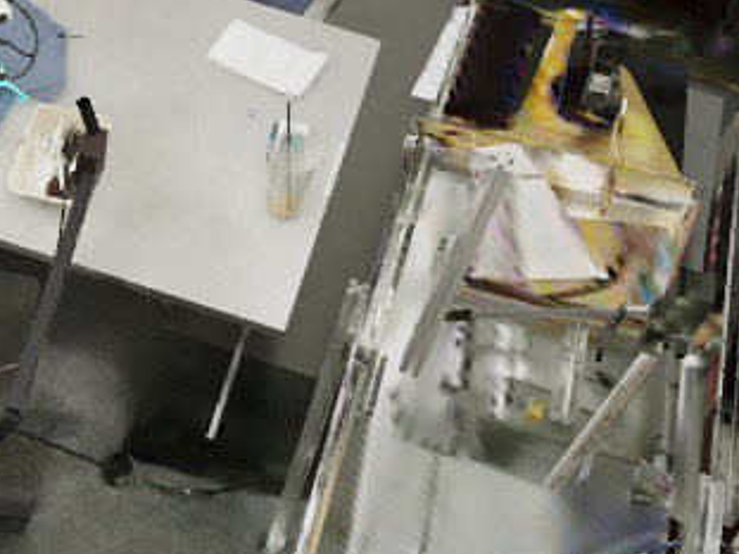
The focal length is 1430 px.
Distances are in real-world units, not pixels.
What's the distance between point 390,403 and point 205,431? Approx. 2.5 feet
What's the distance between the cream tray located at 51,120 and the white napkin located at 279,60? Approx. 1.6 feet
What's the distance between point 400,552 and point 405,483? Approx. 0.4 feet
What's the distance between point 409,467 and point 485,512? Approx. 0.5 feet
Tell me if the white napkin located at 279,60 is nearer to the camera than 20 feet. Yes
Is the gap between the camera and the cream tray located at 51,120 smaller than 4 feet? No
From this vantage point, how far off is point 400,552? Approx. 7.8 feet
